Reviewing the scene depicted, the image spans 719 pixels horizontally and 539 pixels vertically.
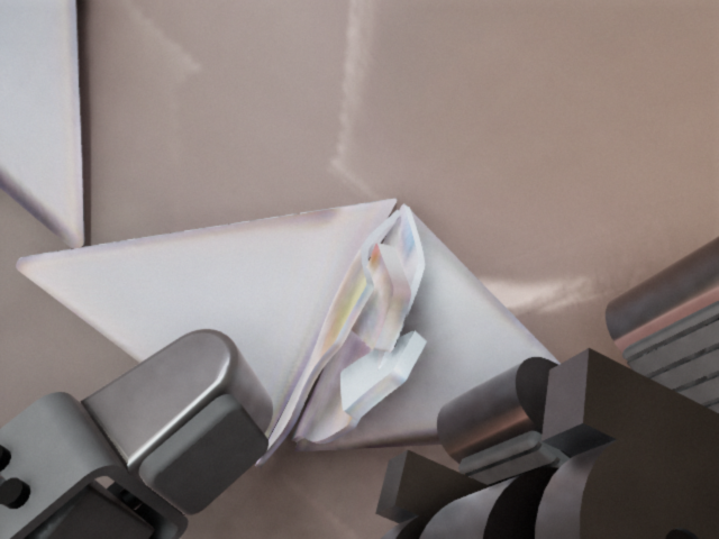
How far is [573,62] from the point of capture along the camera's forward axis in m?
0.142

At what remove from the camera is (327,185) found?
0.487 ft

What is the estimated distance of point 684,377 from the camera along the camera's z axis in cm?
10.5

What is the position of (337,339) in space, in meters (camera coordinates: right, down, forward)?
(-0.004, 0.012, 0.118)

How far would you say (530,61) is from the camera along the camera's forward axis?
142mm

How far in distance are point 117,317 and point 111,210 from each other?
0.024 metres

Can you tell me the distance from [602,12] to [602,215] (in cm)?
4.2

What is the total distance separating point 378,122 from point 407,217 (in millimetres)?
21

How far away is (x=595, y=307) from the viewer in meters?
0.160

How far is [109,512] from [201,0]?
95 mm

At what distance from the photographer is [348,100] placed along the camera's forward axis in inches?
5.62

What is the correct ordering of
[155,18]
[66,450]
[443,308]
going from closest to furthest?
[66,450], [155,18], [443,308]

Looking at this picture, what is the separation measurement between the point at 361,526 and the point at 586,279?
0.275 ft

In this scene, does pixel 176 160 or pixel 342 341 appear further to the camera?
pixel 176 160

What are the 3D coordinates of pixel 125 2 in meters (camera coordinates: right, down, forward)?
(-0.046, -0.052, 0.135)

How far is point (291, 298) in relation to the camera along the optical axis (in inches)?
6.08

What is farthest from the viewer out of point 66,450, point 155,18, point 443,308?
point 443,308

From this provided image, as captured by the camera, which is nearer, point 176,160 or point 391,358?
point 391,358

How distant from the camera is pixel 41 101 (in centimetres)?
13.8

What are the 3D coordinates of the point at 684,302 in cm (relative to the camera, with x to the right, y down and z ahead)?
(4.8, 0.5, 10.3)

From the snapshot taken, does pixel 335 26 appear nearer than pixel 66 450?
No

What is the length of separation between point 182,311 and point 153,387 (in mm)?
47

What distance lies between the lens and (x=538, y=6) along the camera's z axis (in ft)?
0.454
